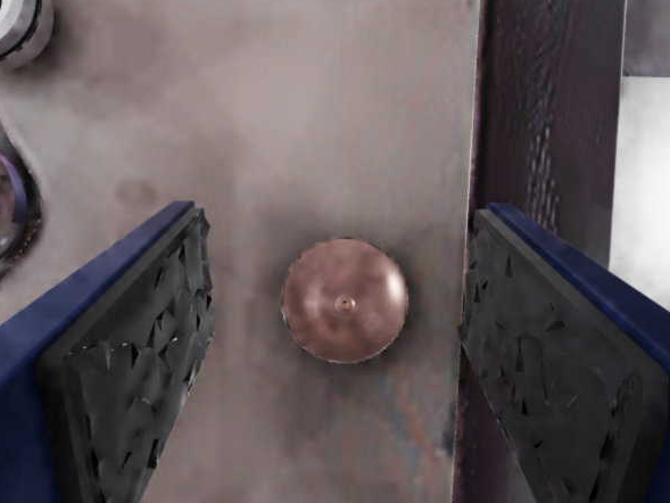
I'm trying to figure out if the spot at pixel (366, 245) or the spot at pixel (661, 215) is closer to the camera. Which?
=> The spot at pixel (366, 245).
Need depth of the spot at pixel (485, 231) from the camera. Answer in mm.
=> 81 mm.
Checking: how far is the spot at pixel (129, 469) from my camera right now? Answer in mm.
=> 52 mm.
